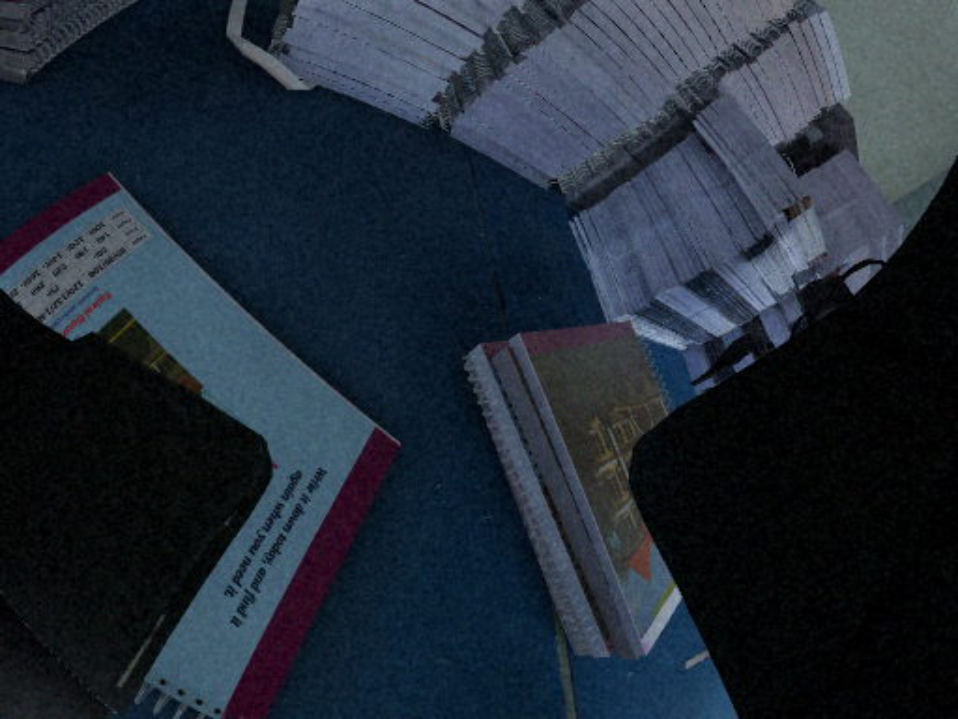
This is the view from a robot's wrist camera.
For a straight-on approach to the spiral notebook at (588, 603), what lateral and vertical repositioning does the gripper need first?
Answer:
Right: 9.8 cm and down: 24.6 cm
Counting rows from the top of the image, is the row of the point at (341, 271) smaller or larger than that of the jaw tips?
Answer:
Smaller
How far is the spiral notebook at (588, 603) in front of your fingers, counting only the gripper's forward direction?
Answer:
13.4 cm
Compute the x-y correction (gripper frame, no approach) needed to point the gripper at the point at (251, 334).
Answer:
Left: 13.4 cm and down: 2.3 cm
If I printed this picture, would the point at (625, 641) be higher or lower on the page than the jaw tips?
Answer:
Lower
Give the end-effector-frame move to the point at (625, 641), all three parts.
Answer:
Right: 13.2 cm, down: 27.5 cm and forward: 10.9 cm
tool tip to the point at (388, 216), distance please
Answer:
35.3 cm
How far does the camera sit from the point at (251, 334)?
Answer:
23.5 cm
